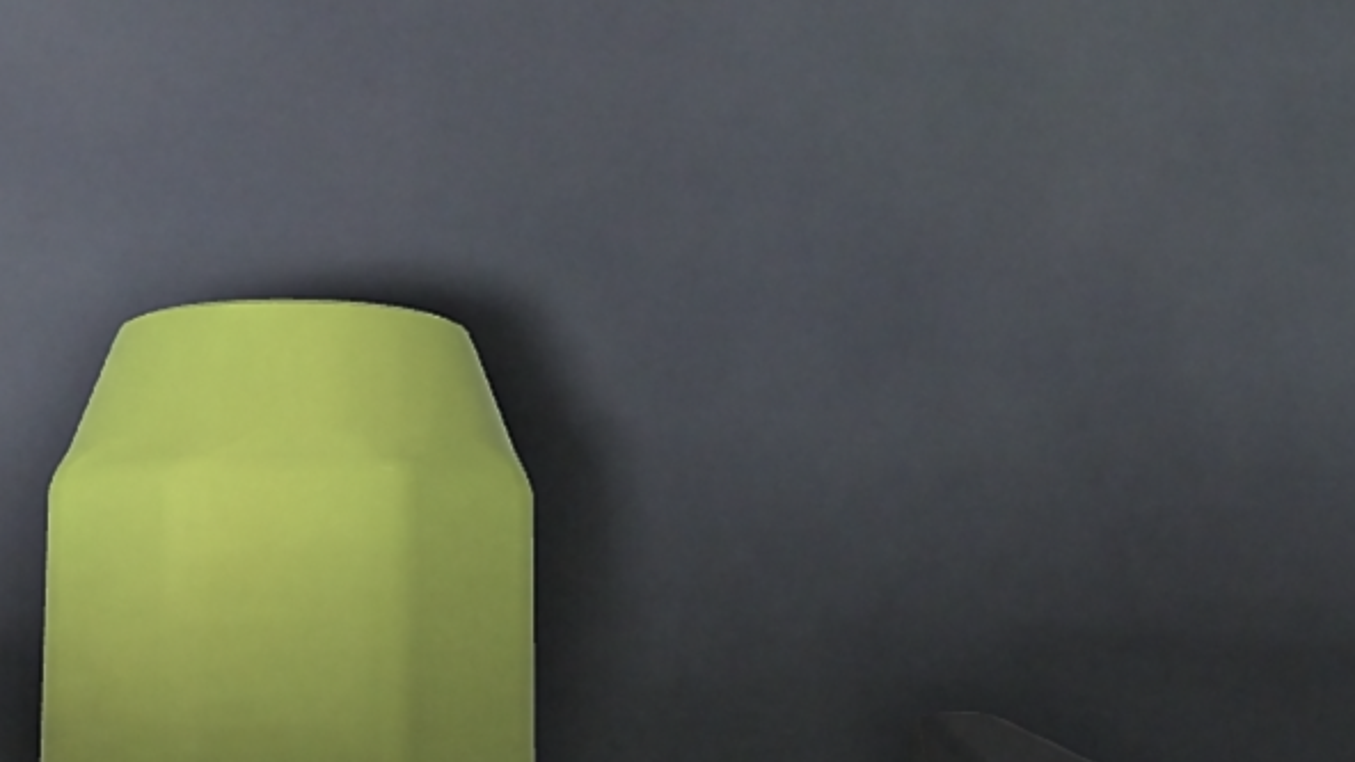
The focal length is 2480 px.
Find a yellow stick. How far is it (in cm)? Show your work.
Location: (250, 712)
Opposite edges: (44, 655), (533, 655)
Apparent size = 533 − 44 = 489 px
Physical size ≈ 1.8 cm
Depth = focal length × physical size ÷ apparent size = 2480 × 1.8 ÷ 489 = 9.1 cm
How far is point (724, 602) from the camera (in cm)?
10.6
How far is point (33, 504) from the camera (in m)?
0.11
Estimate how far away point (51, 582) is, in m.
0.09
